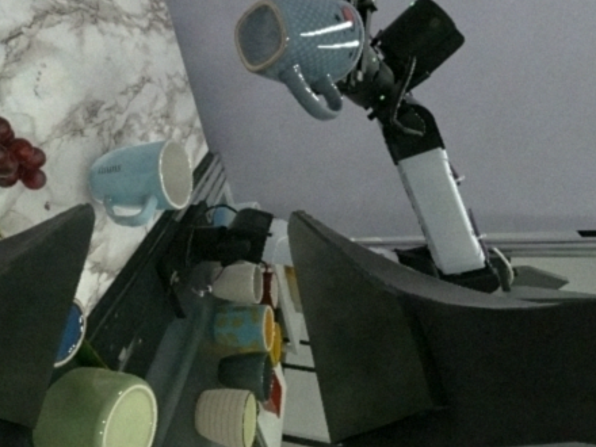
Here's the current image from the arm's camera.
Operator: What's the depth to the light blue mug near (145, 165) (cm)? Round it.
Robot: ~33 cm.
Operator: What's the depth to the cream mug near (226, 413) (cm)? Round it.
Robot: ~63 cm.
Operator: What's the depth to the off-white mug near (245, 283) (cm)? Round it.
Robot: ~70 cm.
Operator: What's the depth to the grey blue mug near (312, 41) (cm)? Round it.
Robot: ~22 cm.
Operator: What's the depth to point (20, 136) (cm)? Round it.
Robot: ~27 cm.
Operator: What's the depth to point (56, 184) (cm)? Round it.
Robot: ~31 cm.
